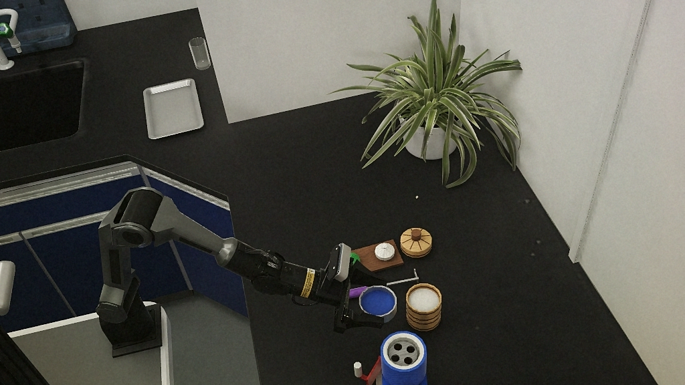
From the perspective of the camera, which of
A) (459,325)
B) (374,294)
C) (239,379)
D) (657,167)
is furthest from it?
(239,379)

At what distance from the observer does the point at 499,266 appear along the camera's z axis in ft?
4.837

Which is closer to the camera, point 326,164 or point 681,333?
point 681,333

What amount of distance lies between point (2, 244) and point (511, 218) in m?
1.518

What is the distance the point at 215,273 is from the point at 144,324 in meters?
0.775

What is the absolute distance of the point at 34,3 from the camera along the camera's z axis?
2.223 meters

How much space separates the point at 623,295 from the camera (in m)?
1.301

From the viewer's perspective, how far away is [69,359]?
1397 millimetres

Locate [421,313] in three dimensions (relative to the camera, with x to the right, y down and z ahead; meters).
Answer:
(0.161, 0.245, 1.319)

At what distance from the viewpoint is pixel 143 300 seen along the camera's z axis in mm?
2343

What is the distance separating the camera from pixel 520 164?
167.2 centimetres

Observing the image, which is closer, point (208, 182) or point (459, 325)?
point (459, 325)

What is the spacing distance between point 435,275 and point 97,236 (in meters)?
1.162

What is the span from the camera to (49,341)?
1.432m

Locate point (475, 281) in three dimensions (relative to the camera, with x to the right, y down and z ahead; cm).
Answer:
(29.8, 19.8, 145.1)

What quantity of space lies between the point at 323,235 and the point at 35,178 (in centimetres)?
87.0

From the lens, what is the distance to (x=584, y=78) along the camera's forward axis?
1260 mm
